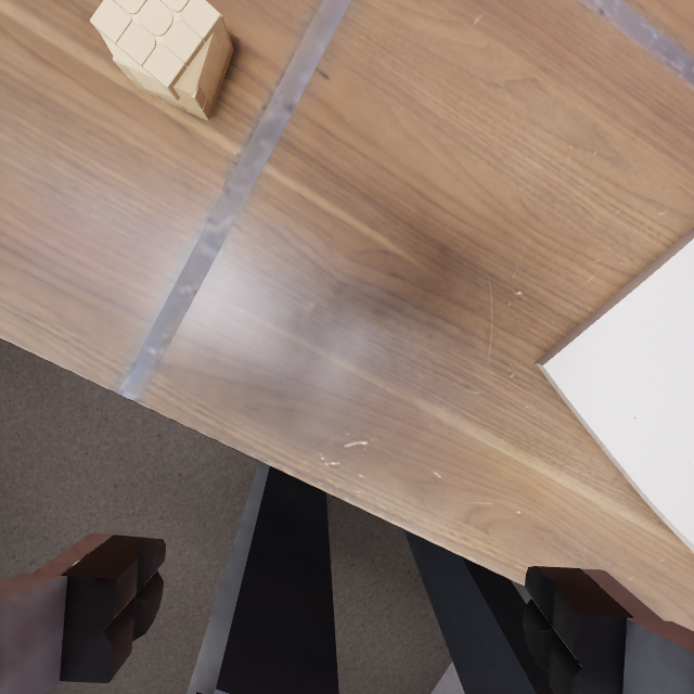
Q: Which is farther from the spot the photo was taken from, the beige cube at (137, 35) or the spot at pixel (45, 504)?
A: the spot at pixel (45, 504)
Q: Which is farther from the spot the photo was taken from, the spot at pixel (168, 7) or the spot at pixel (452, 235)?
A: the spot at pixel (452, 235)
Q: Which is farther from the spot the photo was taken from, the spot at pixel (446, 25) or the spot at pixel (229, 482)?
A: the spot at pixel (229, 482)
